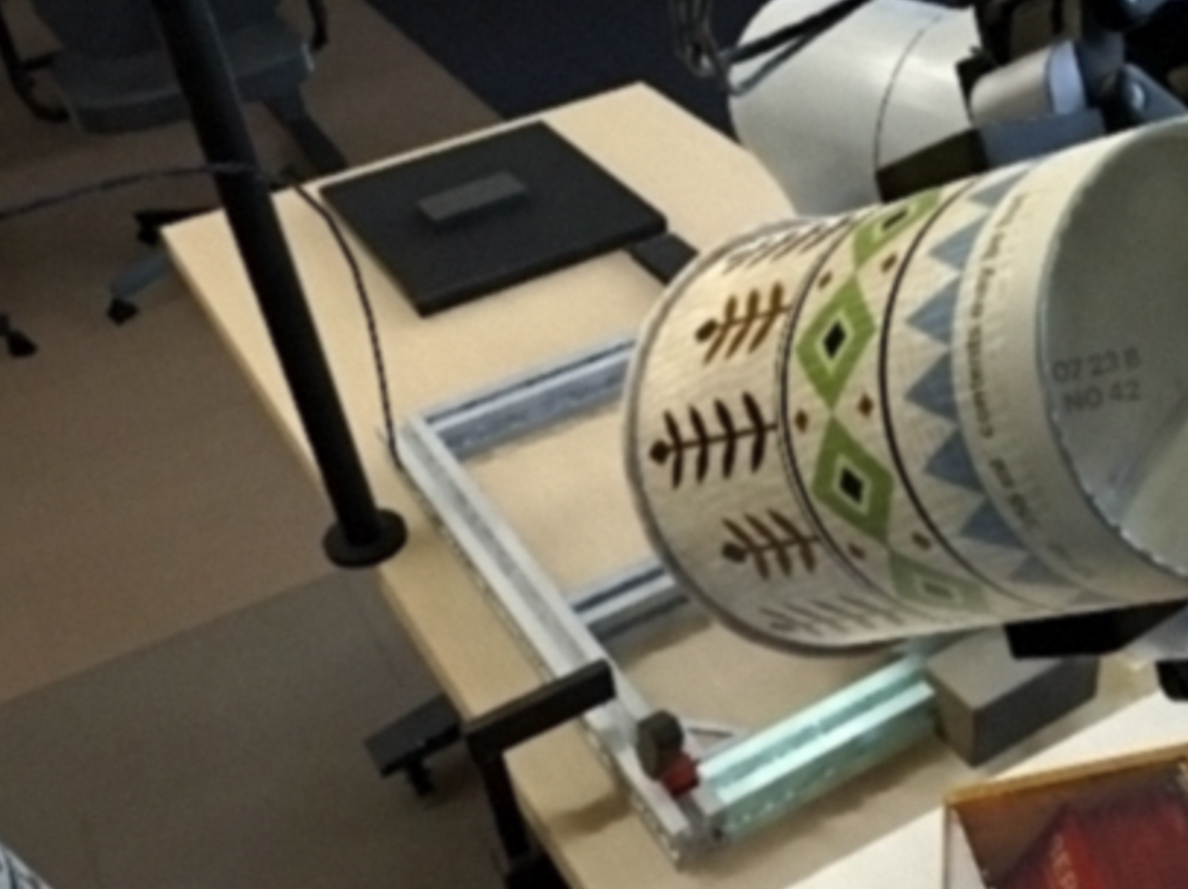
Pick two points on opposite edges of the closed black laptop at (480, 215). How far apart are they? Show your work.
True size ≈ 28.4 cm
Edges: (366, 254), (611, 172)
Size in pixels = √((611 − 366)² + (254 − 172)²) = 258 px
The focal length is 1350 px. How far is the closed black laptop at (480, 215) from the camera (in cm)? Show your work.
Depth = focal length × true size / size in pixels = 1350 × 28.4 / 258 = 148.6 cm
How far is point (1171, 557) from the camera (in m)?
0.178
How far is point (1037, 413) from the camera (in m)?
0.161
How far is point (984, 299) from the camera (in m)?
0.168
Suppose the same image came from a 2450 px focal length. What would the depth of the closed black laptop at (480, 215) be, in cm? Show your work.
Depth = focal length × true size / size in pixels = 2450 × 28.4 / 258 = 269.7 cm
